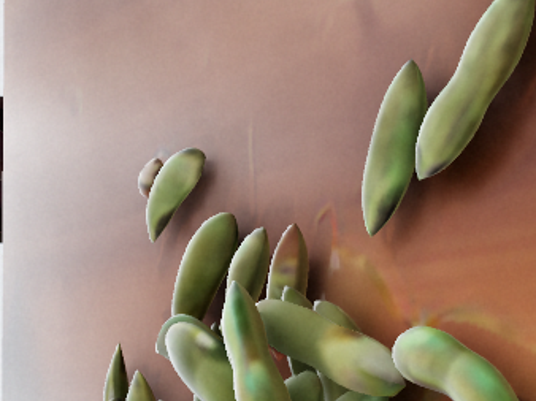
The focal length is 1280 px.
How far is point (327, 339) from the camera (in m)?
0.232
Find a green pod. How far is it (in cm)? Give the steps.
Pixel: (389, 138)
Edges: (372, 237), (415, 63)
Span in the image = sqrt((415 - 372)^2 + (237 - 63)^2) = 179 px
Real span: about 3.3 cm
Depth = focal length * real span / span in the image = 1280 * 3.3 / 179 = 23.6 cm
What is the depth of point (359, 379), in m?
0.225
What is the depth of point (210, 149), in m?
0.295
